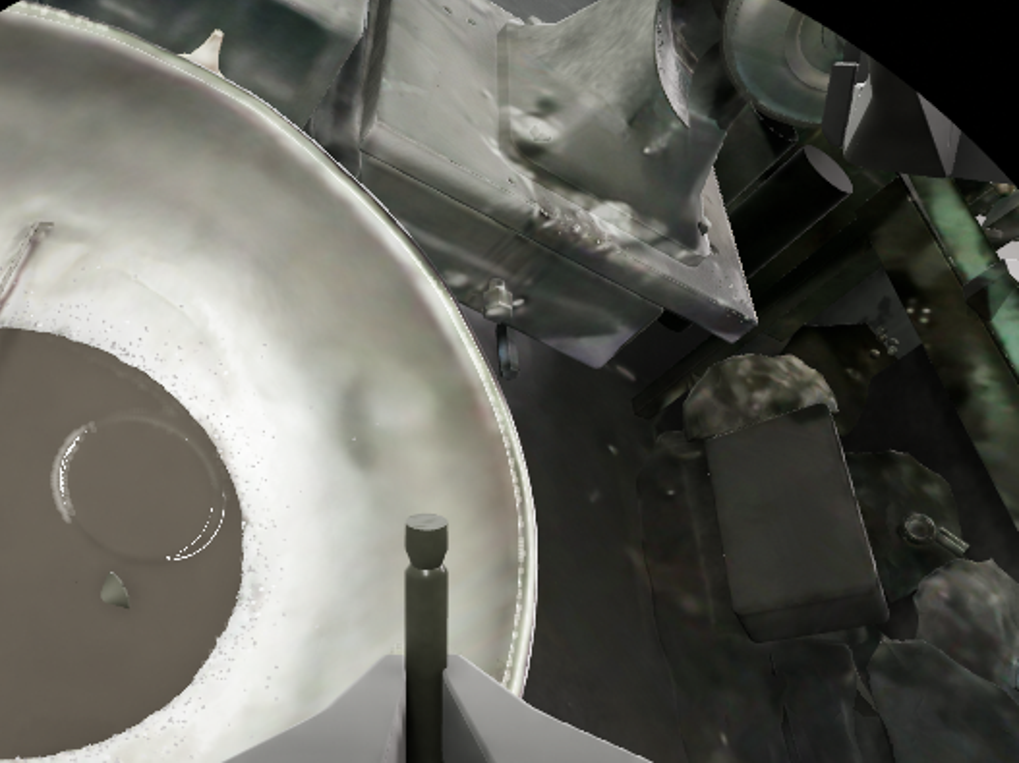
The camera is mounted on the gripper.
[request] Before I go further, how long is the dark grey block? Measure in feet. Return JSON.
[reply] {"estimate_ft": 1.2}
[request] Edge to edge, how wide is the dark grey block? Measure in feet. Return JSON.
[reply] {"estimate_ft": 0.8}
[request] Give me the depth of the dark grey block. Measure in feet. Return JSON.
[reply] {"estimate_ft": 5.2}
